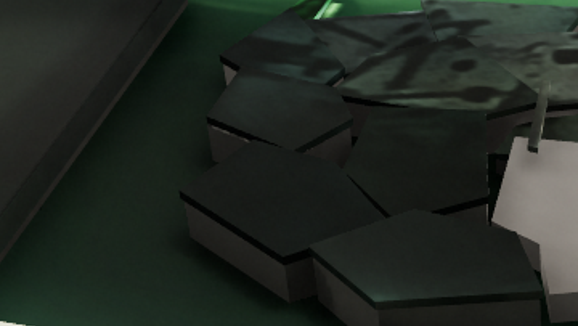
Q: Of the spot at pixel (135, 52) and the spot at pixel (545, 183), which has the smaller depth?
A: The spot at pixel (545, 183) is closer.
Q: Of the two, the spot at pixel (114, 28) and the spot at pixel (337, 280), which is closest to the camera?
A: The spot at pixel (337, 280), I think.
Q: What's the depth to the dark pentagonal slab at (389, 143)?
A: Estimated at 621 millimetres.
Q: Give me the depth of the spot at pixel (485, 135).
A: Its depth is about 619 millimetres.
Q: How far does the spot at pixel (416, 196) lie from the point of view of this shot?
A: Close to 594 millimetres.
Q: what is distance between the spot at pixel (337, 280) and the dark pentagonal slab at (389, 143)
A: My estimate is 71 millimetres.
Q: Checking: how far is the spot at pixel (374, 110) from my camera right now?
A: The depth is 639 millimetres.
